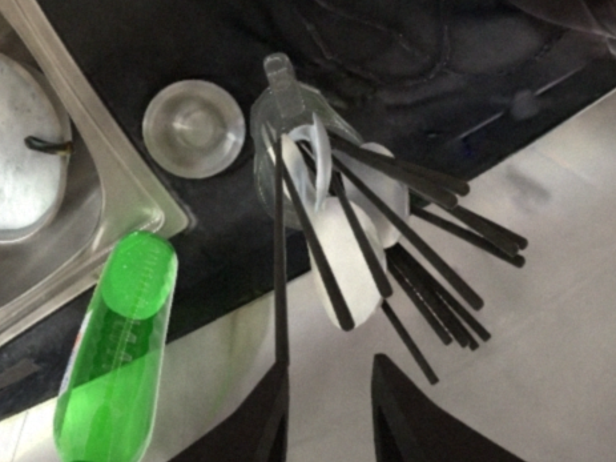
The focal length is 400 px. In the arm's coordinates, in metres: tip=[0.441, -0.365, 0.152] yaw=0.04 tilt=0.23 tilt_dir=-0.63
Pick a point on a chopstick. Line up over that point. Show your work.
Chopstick: at (426, 297)
Spot straight below the gripper: (268, 126)
Gap right in the image ≈ 0.059 m
Gap up in the image ≈ -0.031 m
Image right, in the arm's axes = (cos(yaw), sin(yaw)) = (cos(0.04), sin(0.04)) = (0.999, 0.040)
Image up, in the arm's axes = (-sin(yaw), cos(yaw)) = (-0.040, 0.999)
Move = gap right × image right + gap up × image up = 0.059 × (0.999, 0.040) + (-0.031) × (-0.040, 0.999) = (0.060, -0.029) m
Target = tip + move = (0.441, -0.365) + (0.060, -0.029) = (0.501, -0.394) m
Distance to move = √(0.060² + (-0.029)²) = 0.067 m
Lined up before the move (within 0.02 m)? 0.067 ≥ 0.02, so no
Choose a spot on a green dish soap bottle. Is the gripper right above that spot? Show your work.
Green dish soap bottle: at (131, 338)
Spot straight below the gripper: (268, 126)
Gap right in the image ≈ -0.113 m
Gap up in the image ≈ -0.104 m
Image right, in the arm's axes = (cos(yaw), sin(yaw)) = (cos(0.04), sin(0.04)) = (0.999, 0.040)
Image up, in the arm's axes = (-sin(yaw), cos(yaw)) = (-0.040, 0.999)
Move = gap right × image right + gap up × image up = -0.113 × (0.999, 0.040) + (-0.104) × (-0.040, 0.999) = (-0.109, -0.108) m
Target = tip + move = (0.441, -0.365) + (-0.109, -0.108) = (0.332, -0.473) m
Distance to move = √((-0.109)² + (-0.108)²) = 0.153 m
Lined up (within 0.02 m)? 0.153 ≥ 0.02, so no
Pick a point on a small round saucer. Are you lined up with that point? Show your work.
Small round saucer: at (214, 137)
Spot straight below the gripper: (268, 126)
Gap right in the image ≈ -0.047 m
Gap up in the image ≈ -0.013 m
Image right, in the arm's axes = (cos(yaw), sin(yaw)) = (cos(0.04), sin(0.04)) = (0.999, 0.040)
Image up, in the arm's axes = (-sin(yaw), cos(yaw)) = (-0.040, 0.999)
Move = gap right × image right + gap up × image up = -0.047 × (0.999, 0.040) + (-0.013) × (-0.040, 0.999) = (-0.046, -0.015) m
Target = tip + move = (0.441, -0.365) + (-0.046, -0.015) = (0.395, -0.380) m
Distance to move = √((-0.046)² + (-0.015)²) = 0.048 m
Lined up (within 0.02 m)? 0.048 ≥ 0.02, so no
